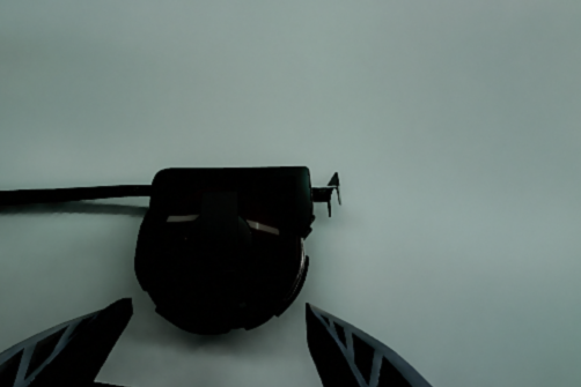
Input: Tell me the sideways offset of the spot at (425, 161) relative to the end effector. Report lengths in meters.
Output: 0.138 m to the right
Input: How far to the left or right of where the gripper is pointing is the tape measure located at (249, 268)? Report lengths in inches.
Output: 0.6 in to the right
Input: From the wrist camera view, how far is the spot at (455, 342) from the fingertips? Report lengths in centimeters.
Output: 13.6 cm
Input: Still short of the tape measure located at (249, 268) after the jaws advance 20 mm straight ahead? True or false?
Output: False
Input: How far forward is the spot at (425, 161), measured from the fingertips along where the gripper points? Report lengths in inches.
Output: 3.5 in
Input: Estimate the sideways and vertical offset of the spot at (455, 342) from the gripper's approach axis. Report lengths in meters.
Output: 0.131 m to the right; 0.031 m down
